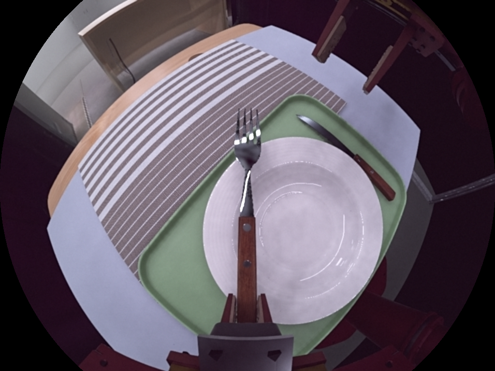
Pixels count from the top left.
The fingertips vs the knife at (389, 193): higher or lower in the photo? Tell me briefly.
The fingertips are lower in the photo.
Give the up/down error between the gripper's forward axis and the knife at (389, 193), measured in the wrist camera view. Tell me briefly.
Jog 8.1 cm up.
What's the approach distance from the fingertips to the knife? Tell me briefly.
8.7 cm forward.
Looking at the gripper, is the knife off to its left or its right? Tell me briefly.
Pretty sure it's right.
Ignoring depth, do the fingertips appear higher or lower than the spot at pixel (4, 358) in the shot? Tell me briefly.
In the shot, the fingertips appear higher than the spot at pixel (4, 358).
